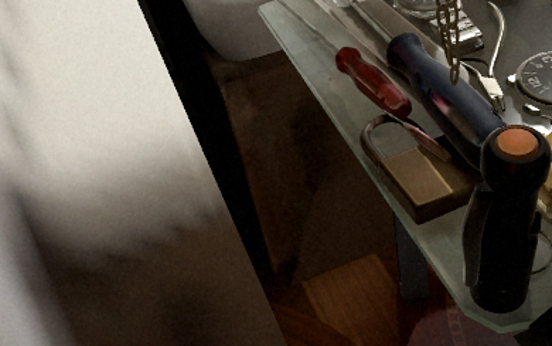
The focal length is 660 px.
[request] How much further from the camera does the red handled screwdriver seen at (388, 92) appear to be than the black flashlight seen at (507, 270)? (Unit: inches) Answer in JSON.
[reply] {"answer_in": 4.0}
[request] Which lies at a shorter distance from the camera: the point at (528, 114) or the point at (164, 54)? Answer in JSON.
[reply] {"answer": "point at (528, 114)"}
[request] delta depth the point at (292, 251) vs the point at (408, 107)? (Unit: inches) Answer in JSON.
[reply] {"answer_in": 31.0}
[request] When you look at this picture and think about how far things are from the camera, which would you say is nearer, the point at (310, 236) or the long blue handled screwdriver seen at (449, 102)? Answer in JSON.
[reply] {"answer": "long blue handled screwdriver seen at (449, 102)"}
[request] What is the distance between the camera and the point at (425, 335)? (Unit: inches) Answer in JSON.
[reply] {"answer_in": 41.4}
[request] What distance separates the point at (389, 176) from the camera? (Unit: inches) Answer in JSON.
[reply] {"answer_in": 11.7}
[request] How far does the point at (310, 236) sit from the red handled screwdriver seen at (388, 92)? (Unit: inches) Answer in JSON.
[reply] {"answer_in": 31.1}
